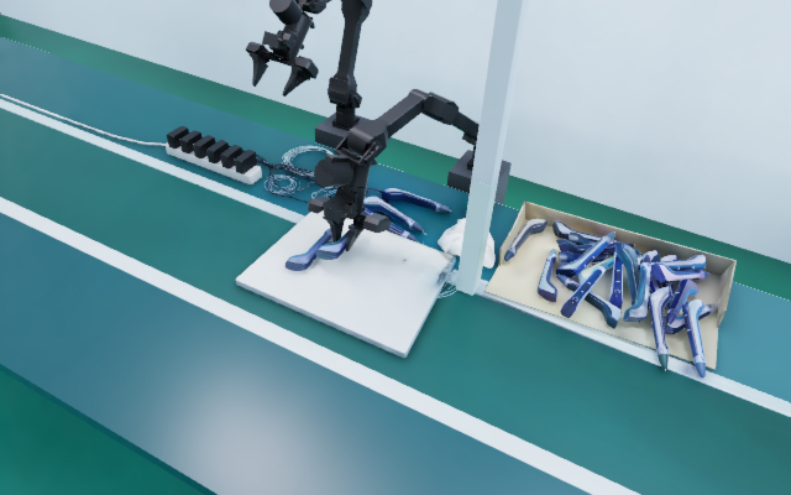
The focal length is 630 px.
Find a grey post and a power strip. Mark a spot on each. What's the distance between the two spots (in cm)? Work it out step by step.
Grey post: pixel (516, 21), depth ≈ 100.9 cm
Power strip: pixel (182, 147), depth ≈ 174.6 cm
Offset in the image plane ≈ 79.4 cm
Depth offset = 174.6 - 100.9 = 73.7 cm
Total distance = sqrt(offset in the image plane^2 + depth offset^2) = sqrt(79.4^2 + 73.7^2) = 108.3 cm
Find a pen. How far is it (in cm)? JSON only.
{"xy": [524, 233], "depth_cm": 154.8}
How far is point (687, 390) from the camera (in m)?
1.23
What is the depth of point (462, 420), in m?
1.16
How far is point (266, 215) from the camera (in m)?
1.60
